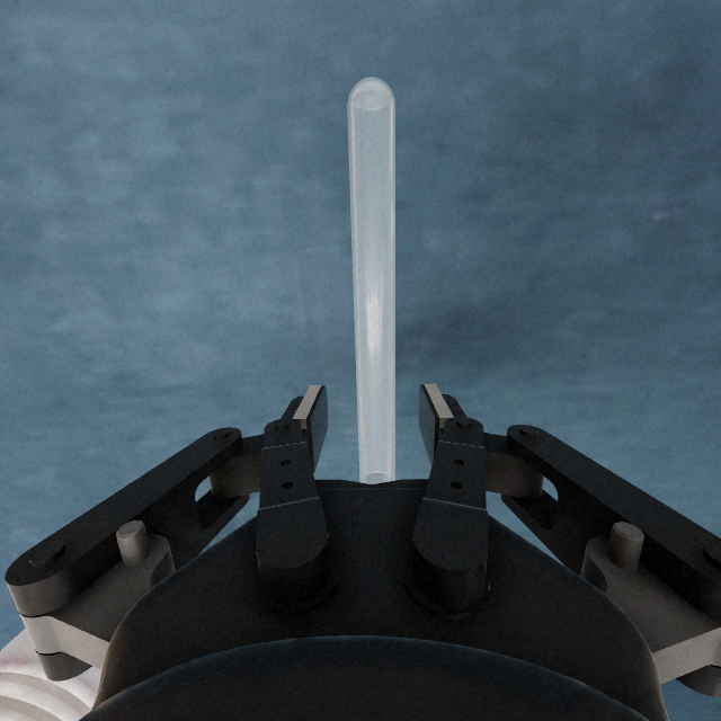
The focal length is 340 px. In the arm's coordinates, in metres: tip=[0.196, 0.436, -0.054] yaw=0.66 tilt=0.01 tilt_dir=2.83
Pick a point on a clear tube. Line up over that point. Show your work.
Clear tube: pixel (373, 94)
Where the gripper would land: (373, 391)
Error right in the picture ≈ 0.003 m
Error up in the picture ≈ 0.129 m
Picture right, in the arm's axes = (cos(yaw), sin(yaw)) = (cos(0.66), sin(0.66)) = (0.790, 0.613)
Picture up, in the arm's axes = (-sin(yaw), cos(yaw)) = (-0.613, 0.790)
Move = error right · picture right + error up · picture up = 0.003 · (0.790, 0.613) + 0.129 · (-0.613, 0.790) = (-0.077, 0.104) m
Goal = tip + move = (0.196, 0.436) + (-0.077, 0.104) = (0.119, 0.540) m
Length of the move = √((-0.077)² + 0.104²) = 0.129 m
Lined up already (within 0.02 m)? 0.129 ≥ 0.02, so no
